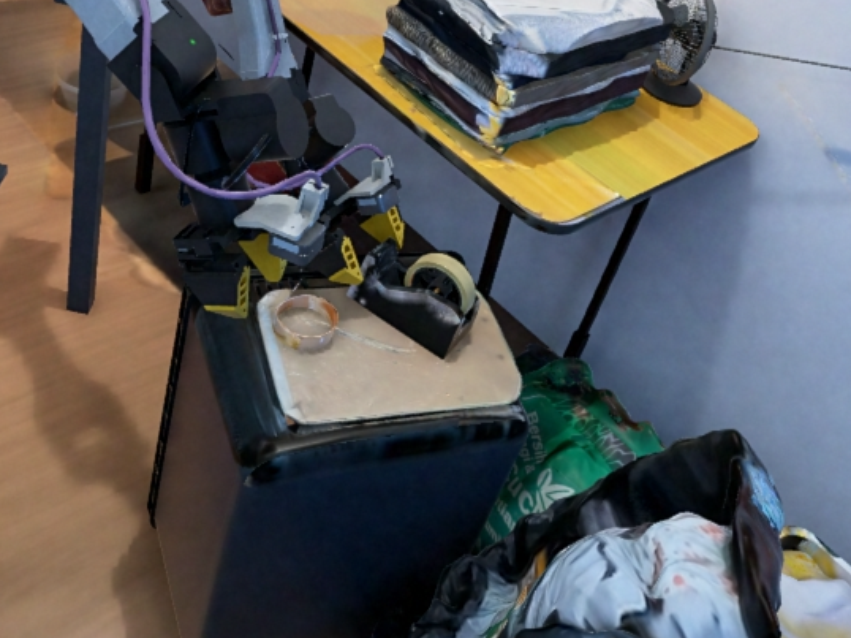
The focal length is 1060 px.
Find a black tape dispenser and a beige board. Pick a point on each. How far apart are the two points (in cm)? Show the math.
Black tape dispenser: at (440, 328), depth ~ 134.8 cm
Beige board: at (320, 387), depth ~ 127.3 cm
Difference across the image ~ 15.7 cm
Depth difference = 134.8 - 127.3 = 7.5 cm
Total distance = sqrt(difference across the image**2 + depth difference**2) = sqrt(15.7**2 + 7.5**2) = 17.4 cm
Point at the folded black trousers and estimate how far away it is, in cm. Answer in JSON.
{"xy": [544, 65], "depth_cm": 141.7}
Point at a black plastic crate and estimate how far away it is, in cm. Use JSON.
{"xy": [396, 496], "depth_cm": 133.4}
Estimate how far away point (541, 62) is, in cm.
141.5
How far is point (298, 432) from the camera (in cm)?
122.8
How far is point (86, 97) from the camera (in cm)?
175.5
